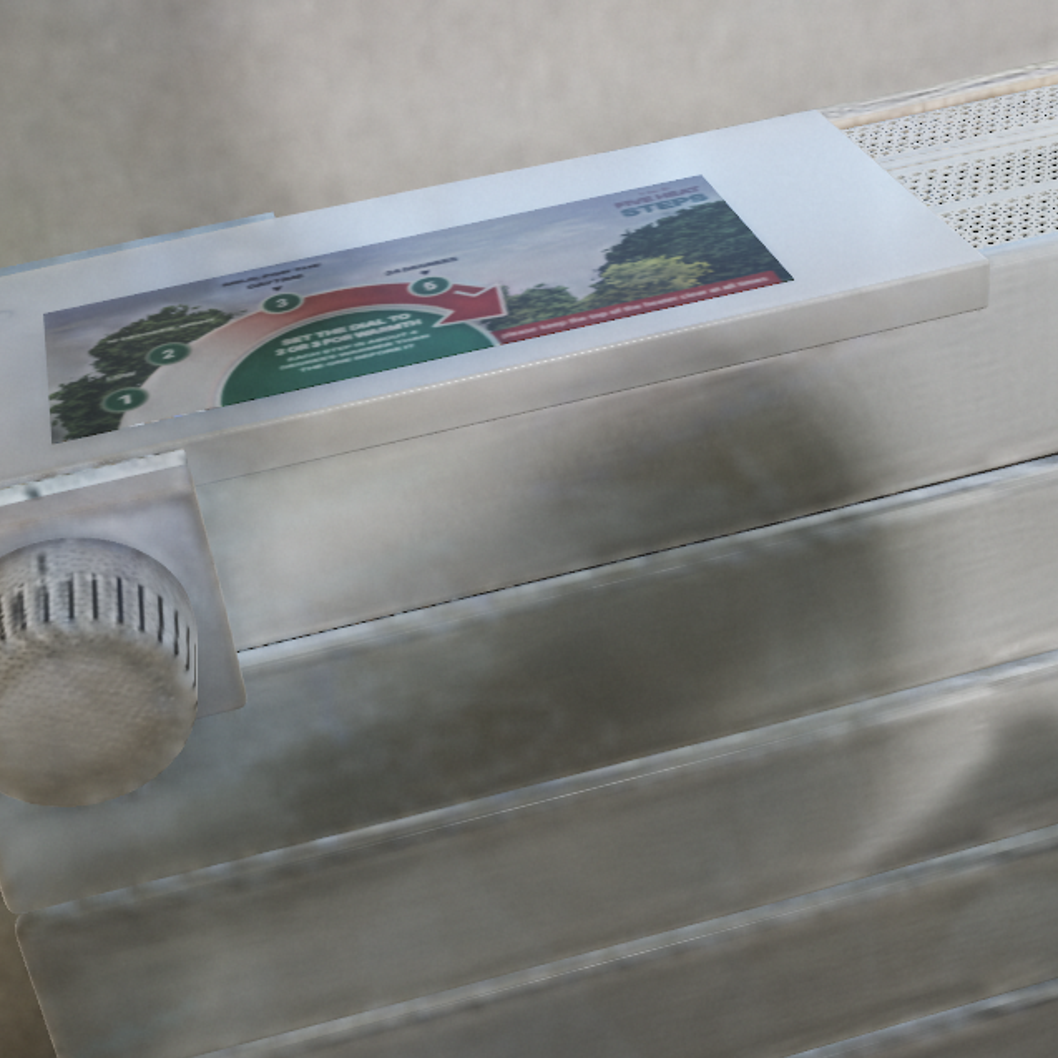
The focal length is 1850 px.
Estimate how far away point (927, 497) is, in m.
0.541
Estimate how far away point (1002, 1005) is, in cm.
65.5
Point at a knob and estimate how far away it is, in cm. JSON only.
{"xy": [63, 645], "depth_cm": 43.9}
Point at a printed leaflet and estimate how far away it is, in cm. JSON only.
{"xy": [587, 284], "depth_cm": 51.7}
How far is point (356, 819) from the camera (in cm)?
54.5
